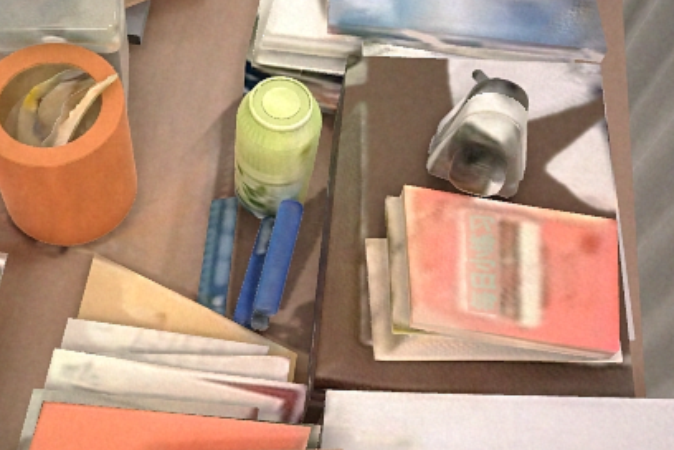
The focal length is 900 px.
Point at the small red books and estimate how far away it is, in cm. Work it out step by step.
Location: (478, 275)
Opposite edges: (404, 258), (617, 289)
Apparent size = sqrt((617 - 404)^2 + (289 - 258)^2) = 215 px
Physical size ≈ 17.1 cm
Distance = focal length * physical size / apparent size = 900 * 17.1 / 215 = 71.6 cm
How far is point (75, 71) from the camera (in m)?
0.86
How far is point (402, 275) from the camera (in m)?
0.74
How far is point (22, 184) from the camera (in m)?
0.81
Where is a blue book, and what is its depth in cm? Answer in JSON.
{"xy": [446, 12], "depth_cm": 91.6}
